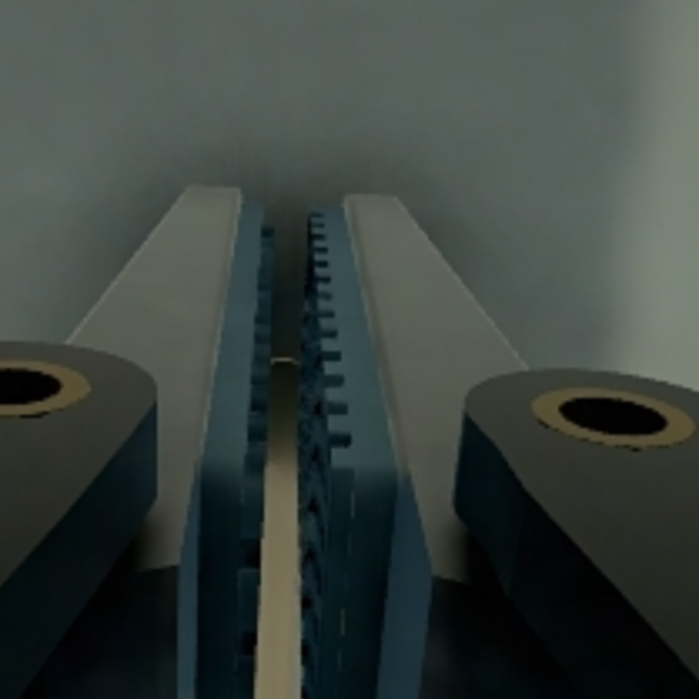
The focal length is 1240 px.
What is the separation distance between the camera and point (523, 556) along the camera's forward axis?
40 millimetres

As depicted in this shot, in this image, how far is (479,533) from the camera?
0.147 feet

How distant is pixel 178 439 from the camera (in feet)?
0.183

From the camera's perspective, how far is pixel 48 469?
3.8 cm

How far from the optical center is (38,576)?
0.034m

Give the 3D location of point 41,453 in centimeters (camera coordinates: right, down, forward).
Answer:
(-1.0, 0.3, 4.0)

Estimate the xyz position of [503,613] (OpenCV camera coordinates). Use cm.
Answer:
(0.5, 0.9, 4.3)

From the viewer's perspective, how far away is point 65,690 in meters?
0.043

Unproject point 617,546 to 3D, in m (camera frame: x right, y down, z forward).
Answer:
(0.008, 0.006, 0.036)

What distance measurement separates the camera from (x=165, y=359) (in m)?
0.066

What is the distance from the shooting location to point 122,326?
0.235 ft

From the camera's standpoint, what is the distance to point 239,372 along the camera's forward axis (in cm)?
6.8
